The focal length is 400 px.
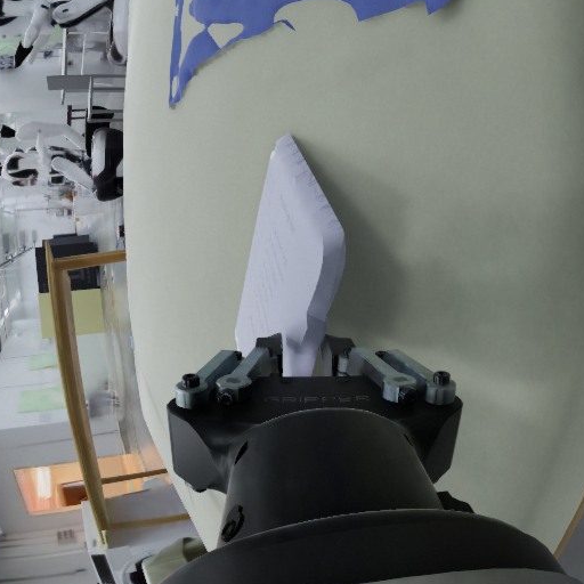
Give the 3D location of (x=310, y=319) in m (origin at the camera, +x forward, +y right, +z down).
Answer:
(0.202, 0.009, 0.014)

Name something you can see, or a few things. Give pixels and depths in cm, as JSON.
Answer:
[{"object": "notebook", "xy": [315, 245], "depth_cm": 19.4}]

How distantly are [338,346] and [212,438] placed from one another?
0.310ft

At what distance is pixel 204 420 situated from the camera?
0.108 m

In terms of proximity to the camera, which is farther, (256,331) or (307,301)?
(256,331)

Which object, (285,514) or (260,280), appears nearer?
(285,514)

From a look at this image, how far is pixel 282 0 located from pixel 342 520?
30.9 centimetres

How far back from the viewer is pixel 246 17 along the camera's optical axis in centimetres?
28.4

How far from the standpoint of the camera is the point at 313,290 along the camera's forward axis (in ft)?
0.642

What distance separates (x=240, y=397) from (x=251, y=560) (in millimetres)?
81

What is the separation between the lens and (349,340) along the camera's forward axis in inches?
7.69

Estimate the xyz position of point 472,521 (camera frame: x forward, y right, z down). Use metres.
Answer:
(0.040, 0.022, 0.027)

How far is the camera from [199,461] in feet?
0.348

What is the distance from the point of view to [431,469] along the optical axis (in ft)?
0.354

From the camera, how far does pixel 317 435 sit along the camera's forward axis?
0.259ft

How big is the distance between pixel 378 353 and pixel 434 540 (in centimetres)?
12.8

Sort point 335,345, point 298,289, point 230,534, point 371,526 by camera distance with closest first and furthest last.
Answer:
point 371,526 < point 230,534 < point 335,345 < point 298,289

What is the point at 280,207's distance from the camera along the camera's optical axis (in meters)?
0.253
